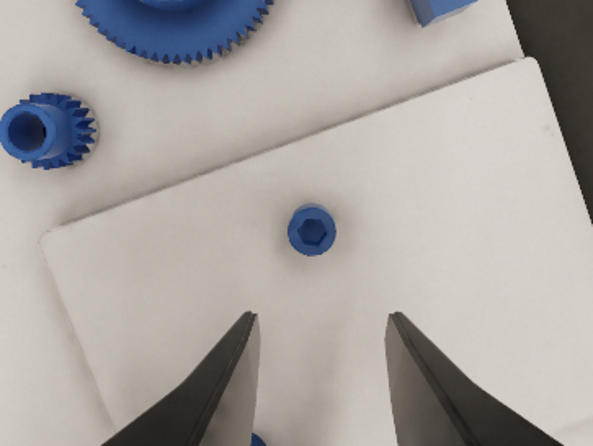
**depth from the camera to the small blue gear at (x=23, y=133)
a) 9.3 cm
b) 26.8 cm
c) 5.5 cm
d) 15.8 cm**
d

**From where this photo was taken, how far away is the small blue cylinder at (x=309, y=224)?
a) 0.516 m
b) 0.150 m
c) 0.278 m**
b

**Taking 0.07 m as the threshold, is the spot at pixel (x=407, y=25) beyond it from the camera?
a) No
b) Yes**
b

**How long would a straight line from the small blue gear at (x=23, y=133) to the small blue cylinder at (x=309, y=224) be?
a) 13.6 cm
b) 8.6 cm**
b

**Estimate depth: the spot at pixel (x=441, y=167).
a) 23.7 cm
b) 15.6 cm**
b

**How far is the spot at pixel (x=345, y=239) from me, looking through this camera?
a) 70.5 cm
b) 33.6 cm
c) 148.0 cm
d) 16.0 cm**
d

